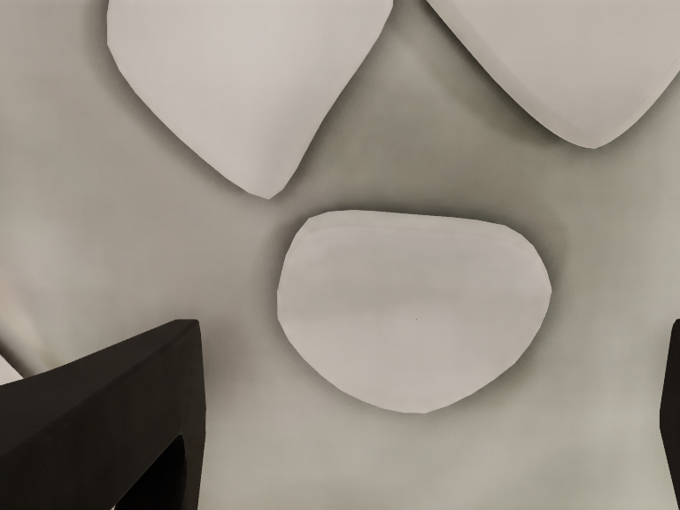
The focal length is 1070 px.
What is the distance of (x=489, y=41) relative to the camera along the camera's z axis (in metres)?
0.12

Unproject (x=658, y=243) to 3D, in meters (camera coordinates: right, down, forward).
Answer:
(0.041, -0.001, 0.137)

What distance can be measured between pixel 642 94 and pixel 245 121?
0.146 ft

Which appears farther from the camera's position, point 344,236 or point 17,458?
point 344,236

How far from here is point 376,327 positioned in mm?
133

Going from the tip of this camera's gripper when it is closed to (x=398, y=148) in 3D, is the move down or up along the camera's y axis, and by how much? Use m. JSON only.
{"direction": "up", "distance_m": 0.026}

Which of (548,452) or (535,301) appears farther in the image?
(548,452)

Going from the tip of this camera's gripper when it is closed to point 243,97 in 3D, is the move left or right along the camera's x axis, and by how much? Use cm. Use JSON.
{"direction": "left", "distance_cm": 2.2}

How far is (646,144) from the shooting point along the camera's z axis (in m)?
0.13

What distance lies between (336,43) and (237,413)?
0.06 metres

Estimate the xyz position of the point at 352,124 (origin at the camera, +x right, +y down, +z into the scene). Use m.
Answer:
(0.002, -0.016, 0.131)

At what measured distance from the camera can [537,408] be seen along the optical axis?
149mm

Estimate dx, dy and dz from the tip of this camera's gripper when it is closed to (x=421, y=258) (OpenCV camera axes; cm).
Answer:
(-0.1, -1.3, 0.8)

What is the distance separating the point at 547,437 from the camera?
0.494 ft

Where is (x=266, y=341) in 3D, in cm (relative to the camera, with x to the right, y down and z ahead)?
(-1.0, 1.2, 14.5)

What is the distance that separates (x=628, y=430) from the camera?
5.90 inches

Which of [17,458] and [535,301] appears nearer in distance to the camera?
[17,458]

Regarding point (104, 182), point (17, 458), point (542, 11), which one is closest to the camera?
point (17, 458)

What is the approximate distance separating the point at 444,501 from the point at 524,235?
0.143 ft

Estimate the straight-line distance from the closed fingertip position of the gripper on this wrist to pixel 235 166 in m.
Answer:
0.03

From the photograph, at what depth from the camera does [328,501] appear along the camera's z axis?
0.512ft

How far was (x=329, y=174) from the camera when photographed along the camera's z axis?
0.13m

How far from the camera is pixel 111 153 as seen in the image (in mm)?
133

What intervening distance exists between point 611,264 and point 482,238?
0.02 metres

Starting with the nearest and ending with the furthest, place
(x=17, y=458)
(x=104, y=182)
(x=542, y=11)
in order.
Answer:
(x=17, y=458)
(x=542, y=11)
(x=104, y=182)
